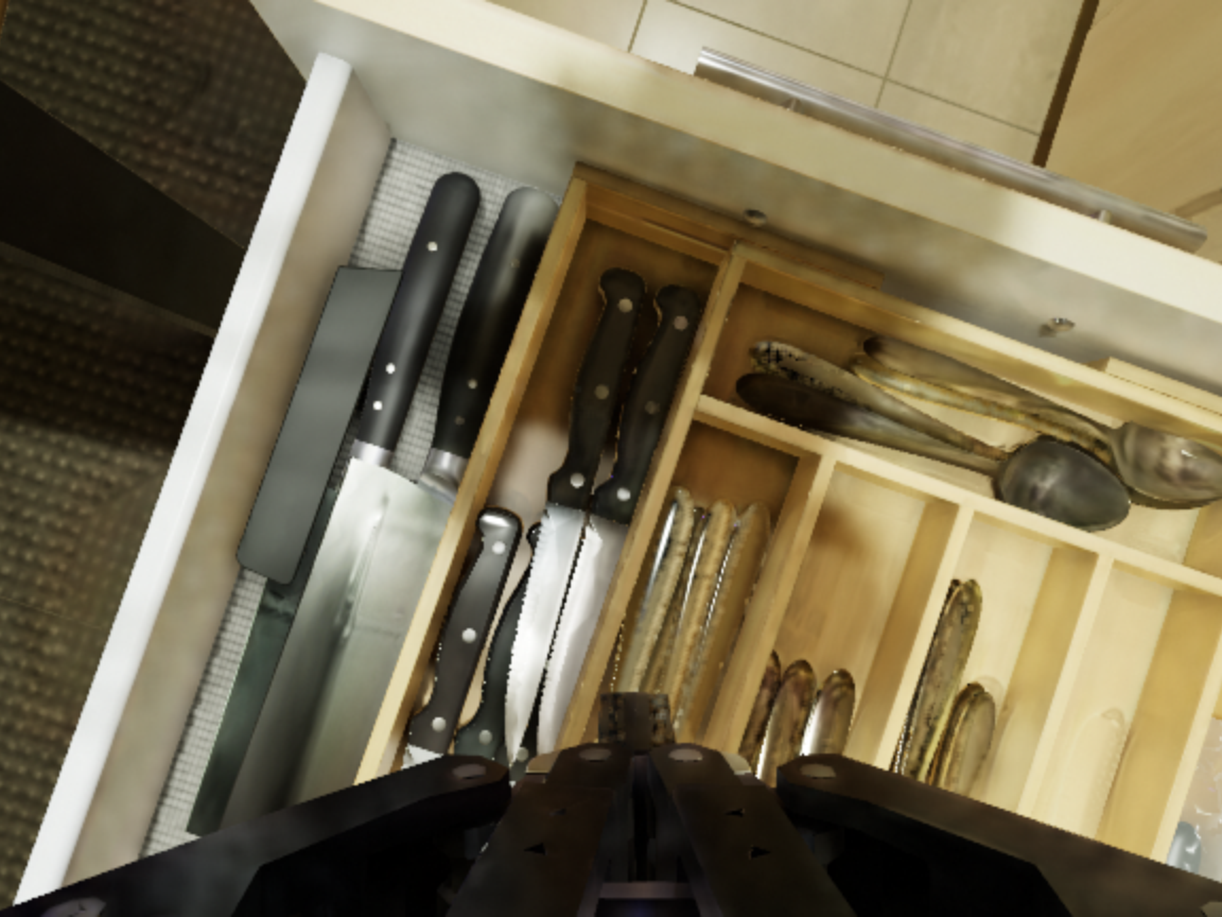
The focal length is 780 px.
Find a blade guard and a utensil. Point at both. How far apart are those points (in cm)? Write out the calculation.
Blade guard: at (312, 393), depth ≈ 33.1 cm
Utensil: at (1066, 499), depth ≈ 33.8 cm
Difference in the image plane ≈ 32.6 cm
Depth difference = 33.8 − 33.1 = 0.7 cm
Total distance = √(difference in the image plane² + depth difference²) = √(32.6² + 0.7²) = 32.6 cm
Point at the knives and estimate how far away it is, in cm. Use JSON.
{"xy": [713, 648], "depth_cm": 33.0}
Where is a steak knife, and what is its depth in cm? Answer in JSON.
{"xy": [478, 616], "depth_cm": 33.1}
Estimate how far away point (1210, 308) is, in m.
0.260
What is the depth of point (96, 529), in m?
1.027
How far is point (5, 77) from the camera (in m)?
1.035
